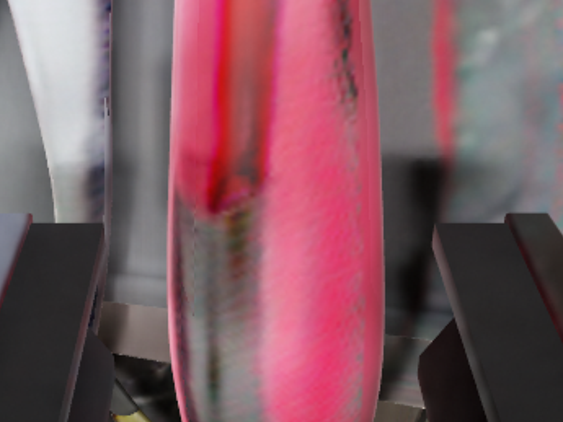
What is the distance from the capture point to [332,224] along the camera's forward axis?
113 millimetres

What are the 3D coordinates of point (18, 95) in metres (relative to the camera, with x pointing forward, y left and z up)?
(0.136, 0.036, 0.016)

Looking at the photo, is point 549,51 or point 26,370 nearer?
point 26,370

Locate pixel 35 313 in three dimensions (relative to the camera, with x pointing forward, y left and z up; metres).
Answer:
(0.089, 0.022, -0.009)

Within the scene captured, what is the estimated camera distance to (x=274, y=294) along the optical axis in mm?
116

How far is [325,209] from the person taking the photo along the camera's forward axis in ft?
0.368

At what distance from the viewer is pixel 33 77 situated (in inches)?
4.89

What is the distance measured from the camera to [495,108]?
0.134 metres

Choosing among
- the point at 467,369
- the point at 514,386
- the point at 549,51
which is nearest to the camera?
the point at 514,386

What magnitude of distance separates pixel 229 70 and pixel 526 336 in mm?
41

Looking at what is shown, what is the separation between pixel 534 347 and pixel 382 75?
5.5 cm

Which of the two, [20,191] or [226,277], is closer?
[226,277]

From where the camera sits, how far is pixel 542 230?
0.337 ft

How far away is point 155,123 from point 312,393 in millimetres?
42

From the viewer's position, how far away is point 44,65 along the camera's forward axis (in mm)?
123

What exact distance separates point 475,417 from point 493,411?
18 millimetres

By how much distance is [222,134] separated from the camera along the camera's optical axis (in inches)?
4.31
